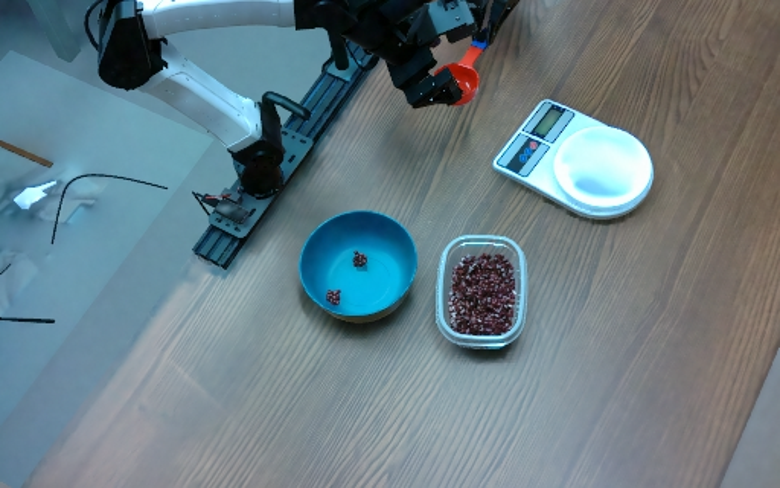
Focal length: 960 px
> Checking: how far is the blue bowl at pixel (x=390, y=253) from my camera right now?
around 1.42 m
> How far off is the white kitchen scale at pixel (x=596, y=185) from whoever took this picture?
around 1.40 m
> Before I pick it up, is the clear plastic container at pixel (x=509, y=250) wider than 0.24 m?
no
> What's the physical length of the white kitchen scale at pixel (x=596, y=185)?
around 0.22 m
